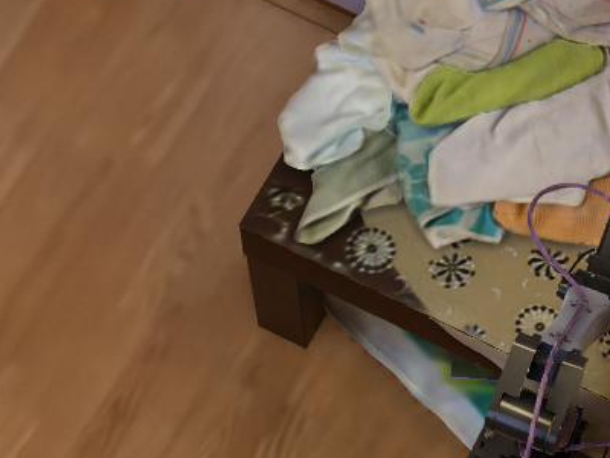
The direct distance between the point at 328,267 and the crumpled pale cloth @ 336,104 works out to 0.2 m.
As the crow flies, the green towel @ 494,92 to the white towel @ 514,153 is 0.1 m.
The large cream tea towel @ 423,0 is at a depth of 4.0 m.
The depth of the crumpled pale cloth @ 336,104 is 4.1 m.
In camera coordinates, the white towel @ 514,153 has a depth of 4.0 m.
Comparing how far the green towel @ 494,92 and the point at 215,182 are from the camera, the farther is the point at 215,182.
